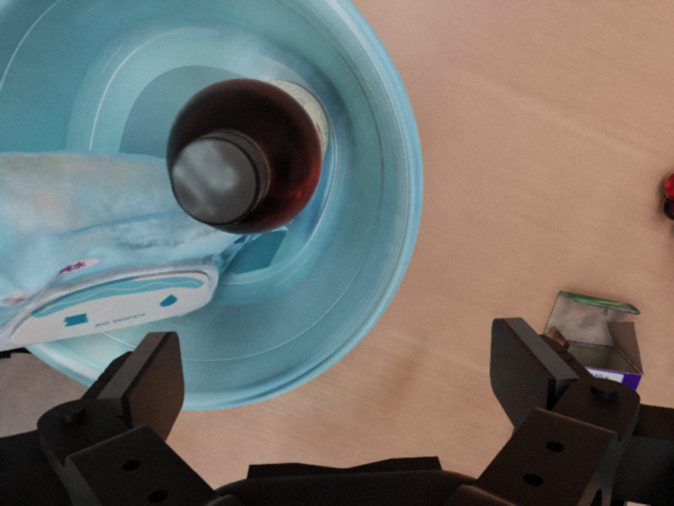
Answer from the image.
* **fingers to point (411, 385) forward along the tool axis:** 236 millimetres.
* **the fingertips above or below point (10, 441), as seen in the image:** Above.
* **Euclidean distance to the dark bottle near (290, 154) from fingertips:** 83 millimetres.
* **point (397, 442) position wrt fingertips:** 56 millimetres right; 195 millimetres down; 239 millimetres forward.
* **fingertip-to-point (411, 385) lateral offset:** 64 millimetres right.
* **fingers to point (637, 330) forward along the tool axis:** 226 millimetres.
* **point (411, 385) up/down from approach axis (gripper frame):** 142 millimetres down.
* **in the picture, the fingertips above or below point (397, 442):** Above.
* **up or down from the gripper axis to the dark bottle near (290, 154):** Up.
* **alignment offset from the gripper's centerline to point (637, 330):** 232 millimetres right; 94 millimetres down.
